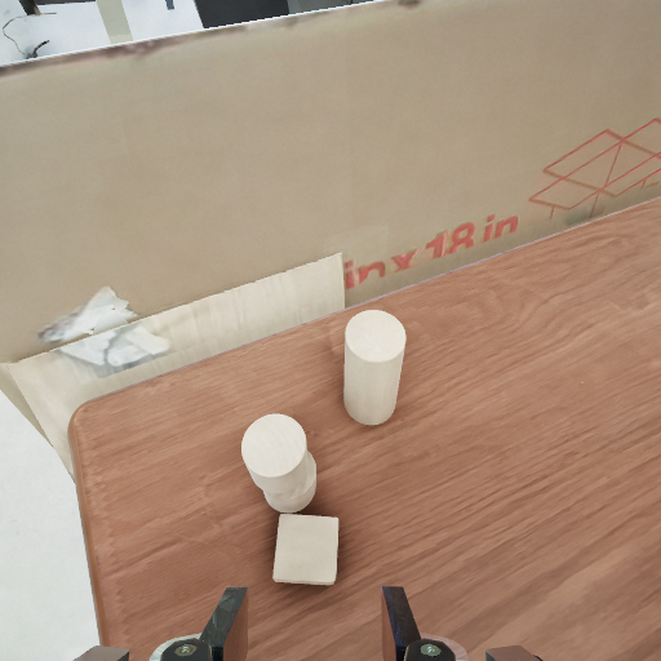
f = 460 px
How far is the wooden cylinder @ (266, 452) in front of your fingers, counting only the gripper's forward direction? Use cm. Just the number. 4.0
How far must you still advance to be level with the block @ (302, 559)? Use cm. Just the number. 6.6
remaining TCP advance to point (112, 294)? Use cm. Just the number. 9.1
Find the gripper-frame vertical offset from the pointing axis to the wooden cylinder @ (266, 452). Use cm. Just the number. Count up as positive. +4.8
Report point (112, 294)'s offset above or below the gripper's aim line in the end effector's frame. Use cm. Just the number. Positive means up. +12.8
How far apart are the jaw tips and point (416, 526)? Use cm. Just the number. 10.2
Before approaching point (32, 267), how far must I move horizontally and vertically to be lined up? Use cm. Just the number. Use signs: + is right and up. -14.7, +13.7
Test item: indicate whether the wooden cylinder @ (266, 452) is located left or right of the gripper. left
